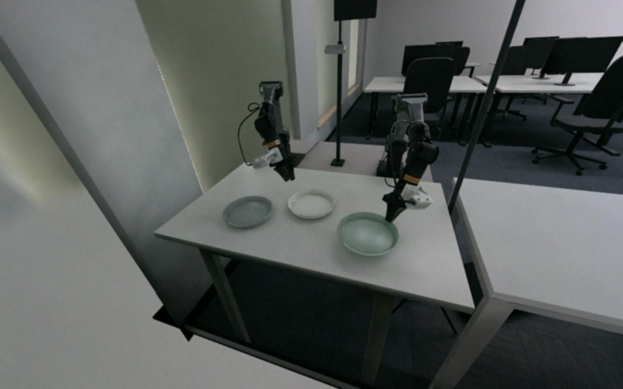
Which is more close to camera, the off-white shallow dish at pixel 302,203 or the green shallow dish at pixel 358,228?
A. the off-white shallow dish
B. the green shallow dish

B

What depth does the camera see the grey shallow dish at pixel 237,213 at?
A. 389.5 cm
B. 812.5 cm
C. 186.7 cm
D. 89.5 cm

D

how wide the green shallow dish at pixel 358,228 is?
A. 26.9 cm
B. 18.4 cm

B

